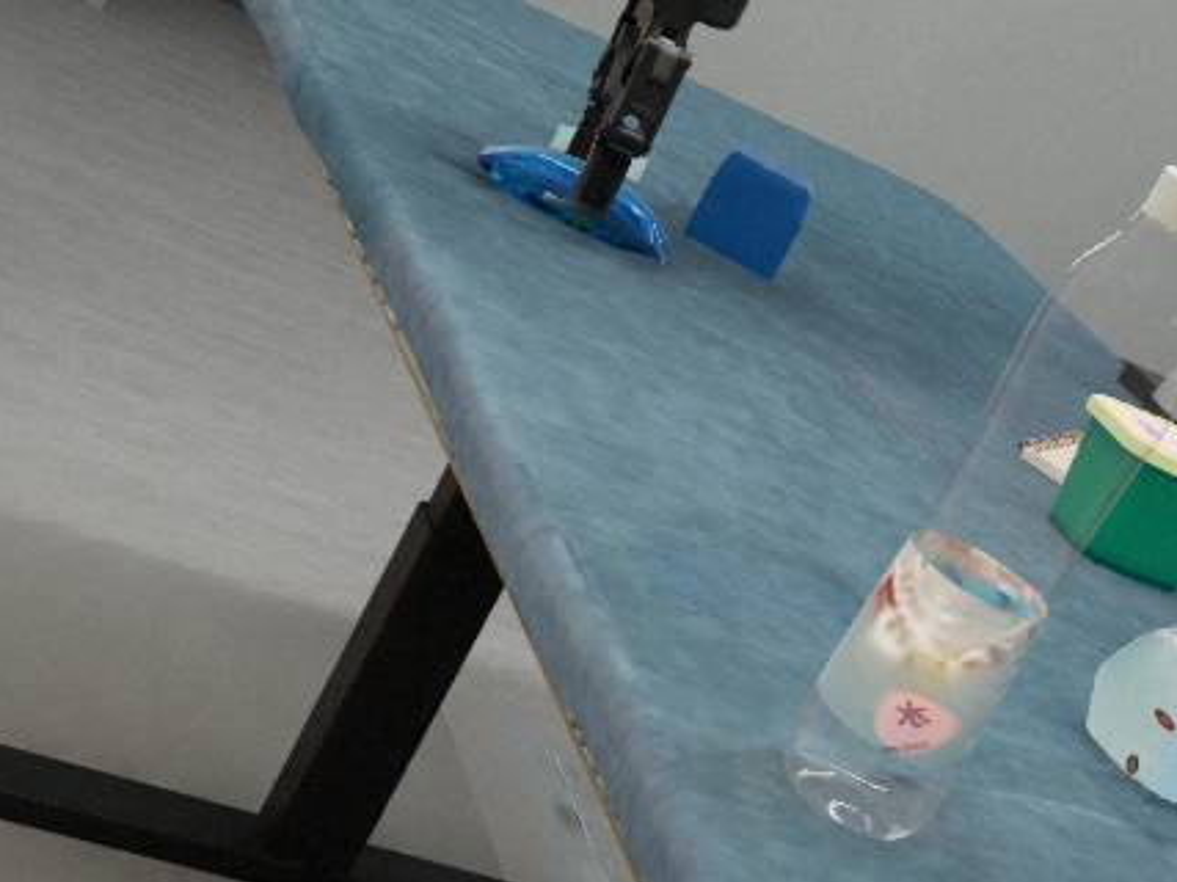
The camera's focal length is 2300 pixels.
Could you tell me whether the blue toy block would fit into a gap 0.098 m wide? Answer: yes
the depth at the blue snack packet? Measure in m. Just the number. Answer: 1.26
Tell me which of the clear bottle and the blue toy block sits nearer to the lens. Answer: clear bottle
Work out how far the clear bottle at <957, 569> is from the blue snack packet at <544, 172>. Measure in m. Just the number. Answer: 0.61
